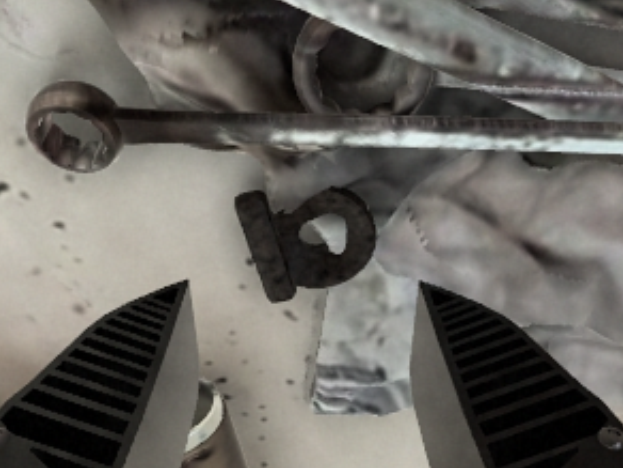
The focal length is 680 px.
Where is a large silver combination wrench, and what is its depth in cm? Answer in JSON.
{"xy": [446, 41], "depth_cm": 13.9}
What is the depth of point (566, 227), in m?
0.181
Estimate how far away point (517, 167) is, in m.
0.170
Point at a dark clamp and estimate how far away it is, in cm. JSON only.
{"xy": [284, 268], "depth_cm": 18.1}
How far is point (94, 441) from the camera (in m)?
0.101
